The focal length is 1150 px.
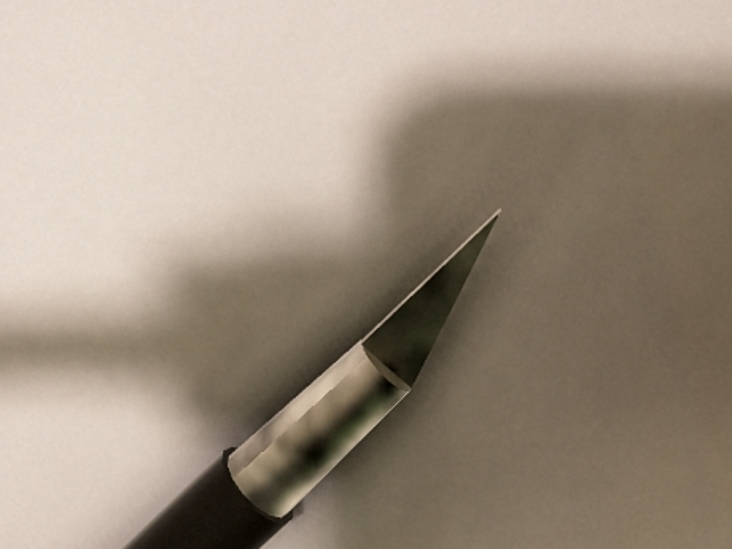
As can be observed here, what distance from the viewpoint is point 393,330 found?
9.5 centimetres

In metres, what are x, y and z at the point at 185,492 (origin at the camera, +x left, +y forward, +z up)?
(0.016, 0.100, -0.019)

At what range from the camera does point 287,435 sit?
0.096 meters

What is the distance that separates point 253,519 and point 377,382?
1.6 centimetres

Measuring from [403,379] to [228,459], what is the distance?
0.017m

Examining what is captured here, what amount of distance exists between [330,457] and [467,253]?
0.068 ft

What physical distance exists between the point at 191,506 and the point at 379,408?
0.019m

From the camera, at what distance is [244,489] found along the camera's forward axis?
0.097m

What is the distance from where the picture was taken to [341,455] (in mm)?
97

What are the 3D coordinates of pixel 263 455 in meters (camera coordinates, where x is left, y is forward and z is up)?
(0.009, 0.097, -0.015)

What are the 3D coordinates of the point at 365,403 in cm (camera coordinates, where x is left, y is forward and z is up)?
(0.0, 9.4, -1.1)

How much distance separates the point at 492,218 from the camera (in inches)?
3.63

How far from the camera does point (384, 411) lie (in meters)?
0.096

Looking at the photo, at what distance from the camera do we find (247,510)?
0.096m

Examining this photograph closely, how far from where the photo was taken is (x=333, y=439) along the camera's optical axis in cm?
9.5

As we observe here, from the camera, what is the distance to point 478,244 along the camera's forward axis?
93mm
